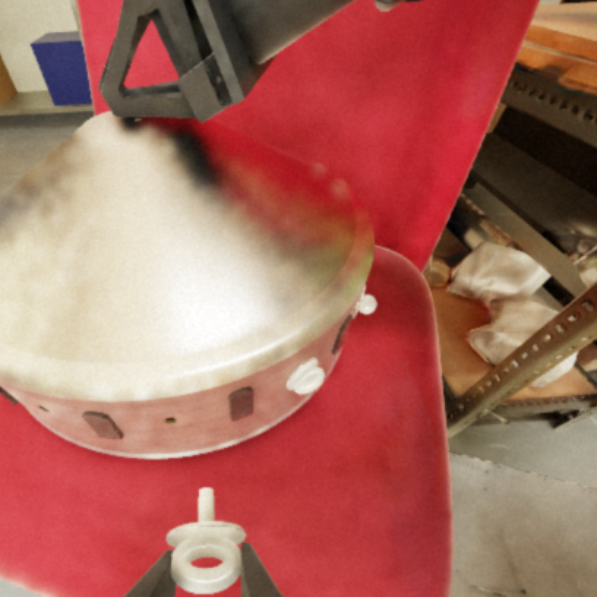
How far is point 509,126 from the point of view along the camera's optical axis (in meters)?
1.532

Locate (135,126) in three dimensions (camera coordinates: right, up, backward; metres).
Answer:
(-0.110, 0.105, -0.204)

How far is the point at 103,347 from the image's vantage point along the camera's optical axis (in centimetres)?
13.9

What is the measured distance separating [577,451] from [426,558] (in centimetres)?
78.0

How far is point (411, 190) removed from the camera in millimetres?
427

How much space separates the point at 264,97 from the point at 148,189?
0.890 feet

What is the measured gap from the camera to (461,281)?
0.913 m

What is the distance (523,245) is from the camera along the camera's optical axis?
4.470 ft

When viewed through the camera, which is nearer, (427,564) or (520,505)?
(427,564)

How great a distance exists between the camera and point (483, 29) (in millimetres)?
372

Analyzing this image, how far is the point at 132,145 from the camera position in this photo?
18.7 centimetres

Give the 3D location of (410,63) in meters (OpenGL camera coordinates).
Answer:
(0.090, 0.211, -0.385)

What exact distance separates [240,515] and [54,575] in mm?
129

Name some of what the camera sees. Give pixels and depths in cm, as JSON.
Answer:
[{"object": "small off-white ring peg", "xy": [193, 540], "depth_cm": 8.0}]

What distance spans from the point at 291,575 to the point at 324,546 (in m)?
0.027

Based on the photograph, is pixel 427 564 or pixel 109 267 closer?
pixel 109 267

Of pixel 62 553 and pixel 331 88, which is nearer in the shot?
pixel 62 553

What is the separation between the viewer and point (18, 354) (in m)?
0.132
